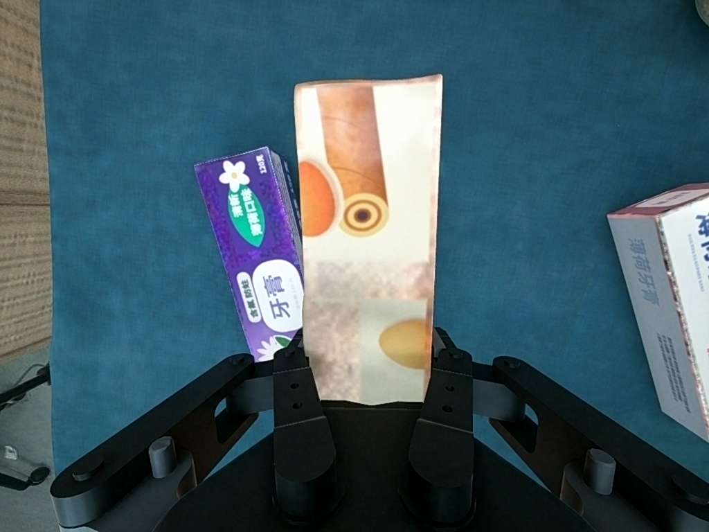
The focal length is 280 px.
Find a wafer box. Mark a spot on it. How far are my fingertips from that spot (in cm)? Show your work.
Where the fingertips would meet: at (370, 338), depth ~ 15.1 cm
Wafer box: at (354, 197), depth ~ 10.4 cm
Ahead = object depth - fingertip depth = 10.4 - 15.1 = -4.7 cm
Right of the fingertips ~ -0.9 cm
Down from the fingertips ~ -6.4 cm
Straight-line distance = sqrt(ahead**2 + right**2 + down**2) = sqrt((-4.7)**2 + (-0.9)**2 + (-6.4)**2) = 8.0 cm
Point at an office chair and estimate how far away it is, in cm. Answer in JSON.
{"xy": [39, 473], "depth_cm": 122.6}
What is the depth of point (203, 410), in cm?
8.3
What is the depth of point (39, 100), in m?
0.657
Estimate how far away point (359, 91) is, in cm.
9.7
